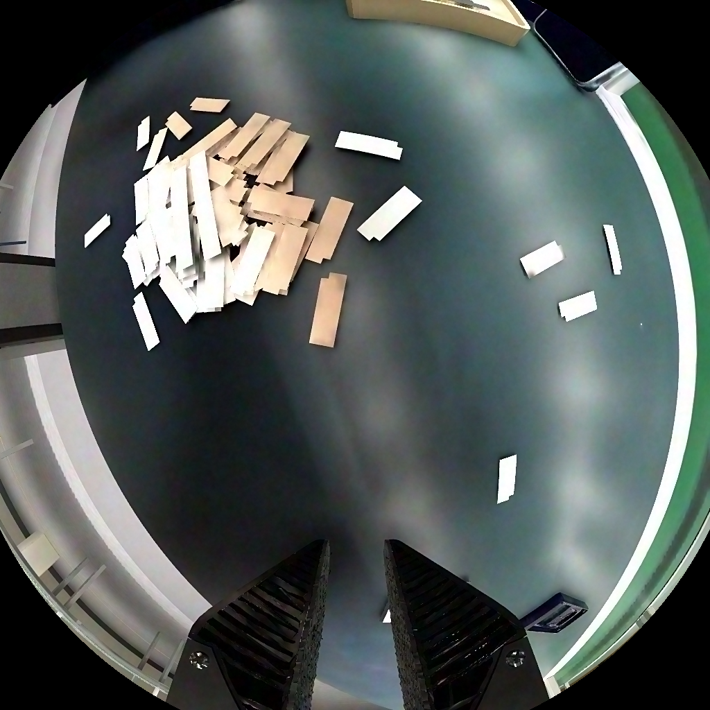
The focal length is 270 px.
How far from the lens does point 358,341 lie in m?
0.086

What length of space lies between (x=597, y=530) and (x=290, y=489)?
0.193m

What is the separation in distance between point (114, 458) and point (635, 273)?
11.15 inches

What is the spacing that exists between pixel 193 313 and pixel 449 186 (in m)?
0.099

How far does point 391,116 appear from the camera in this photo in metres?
0.074

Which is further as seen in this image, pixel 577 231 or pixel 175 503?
pixel 175 503

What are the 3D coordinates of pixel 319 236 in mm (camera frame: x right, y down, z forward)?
(-11, -38, 81)

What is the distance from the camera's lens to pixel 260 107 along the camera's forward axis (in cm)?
7.4

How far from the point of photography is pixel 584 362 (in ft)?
0.280

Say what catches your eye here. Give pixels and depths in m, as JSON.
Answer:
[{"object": "heaped tan strip", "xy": [291, 142], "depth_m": 0.073}]

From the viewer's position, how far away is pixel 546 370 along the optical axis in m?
0.086

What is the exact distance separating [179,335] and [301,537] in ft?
0.316

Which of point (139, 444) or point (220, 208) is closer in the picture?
point (220, 208)

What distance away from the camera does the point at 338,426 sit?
9.0 centimetres

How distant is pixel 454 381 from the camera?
0.087m

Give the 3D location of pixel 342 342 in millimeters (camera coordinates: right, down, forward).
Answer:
(-4, -4, 86)

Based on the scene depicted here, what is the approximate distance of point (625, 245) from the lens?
3.03 inches

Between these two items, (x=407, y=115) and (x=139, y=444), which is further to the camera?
(x=139, y=444)
